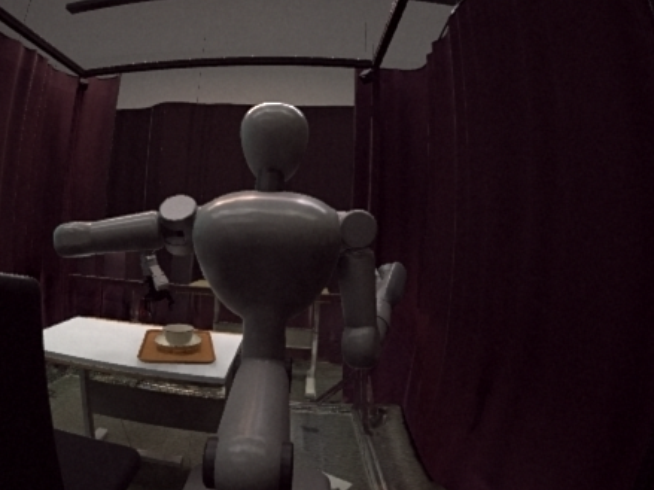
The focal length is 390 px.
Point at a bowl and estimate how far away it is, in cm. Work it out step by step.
Pixel: (178, 338)
Opposite edges: (163, 335), (192, 335)
Apparent size = 192 - 163 = 29 px
Actual size ~ 10.2 cm
Depth = focal length * actual size / apparent size = 390 * 10.2 / 29 = 137.2 cm
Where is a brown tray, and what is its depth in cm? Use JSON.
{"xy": [201, 353], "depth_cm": 131.6}
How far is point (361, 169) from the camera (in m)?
2.395
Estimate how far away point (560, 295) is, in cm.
102.9
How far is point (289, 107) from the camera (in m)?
0.969
